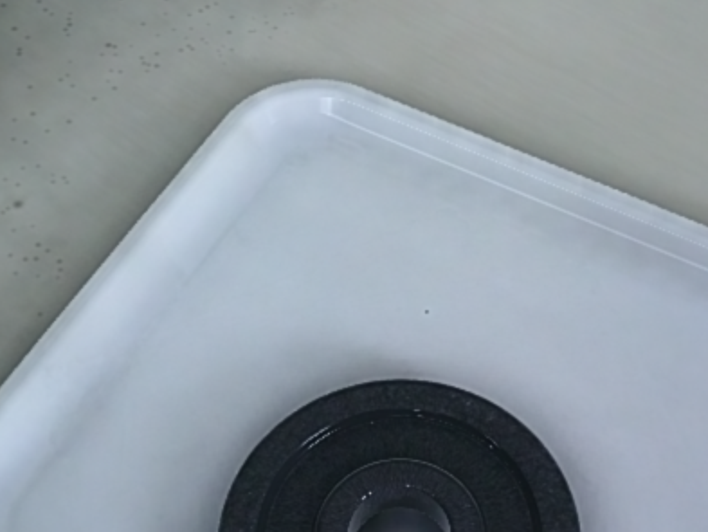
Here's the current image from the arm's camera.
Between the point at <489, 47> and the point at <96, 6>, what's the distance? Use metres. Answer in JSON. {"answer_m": 0.140}
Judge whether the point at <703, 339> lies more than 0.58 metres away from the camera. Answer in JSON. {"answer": false}
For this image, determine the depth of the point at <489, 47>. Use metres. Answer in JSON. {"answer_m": 0.413}
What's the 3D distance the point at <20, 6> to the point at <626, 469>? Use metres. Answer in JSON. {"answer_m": 0.270}
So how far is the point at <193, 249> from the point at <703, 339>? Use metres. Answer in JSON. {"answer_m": 0.154}
